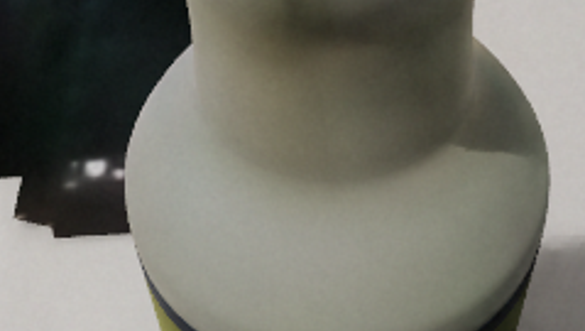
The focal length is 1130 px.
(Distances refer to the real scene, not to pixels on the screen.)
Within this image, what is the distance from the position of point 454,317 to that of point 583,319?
14.7 centimetres

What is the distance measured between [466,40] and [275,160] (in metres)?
0.031

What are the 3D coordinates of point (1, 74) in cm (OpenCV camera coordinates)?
(-9.3, -2.9, 36.5)

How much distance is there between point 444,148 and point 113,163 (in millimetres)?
196

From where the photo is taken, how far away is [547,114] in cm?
34.6

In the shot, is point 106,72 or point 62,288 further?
point 106,72

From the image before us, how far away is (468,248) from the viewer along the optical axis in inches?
6.44

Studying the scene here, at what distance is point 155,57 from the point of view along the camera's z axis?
0.367 meters

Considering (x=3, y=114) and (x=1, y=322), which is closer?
(x=1, y=322)

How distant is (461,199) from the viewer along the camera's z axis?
162 millimetres

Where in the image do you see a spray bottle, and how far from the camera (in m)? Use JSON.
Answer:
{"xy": [397, 153], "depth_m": 0.153}

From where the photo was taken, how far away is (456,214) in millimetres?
162

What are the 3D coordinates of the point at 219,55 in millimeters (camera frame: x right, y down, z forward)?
(-9, -14, 146)

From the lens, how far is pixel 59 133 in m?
0.349

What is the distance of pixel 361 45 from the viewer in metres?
0.135

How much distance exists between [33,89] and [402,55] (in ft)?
0.792

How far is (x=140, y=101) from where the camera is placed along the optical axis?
35.5 cm
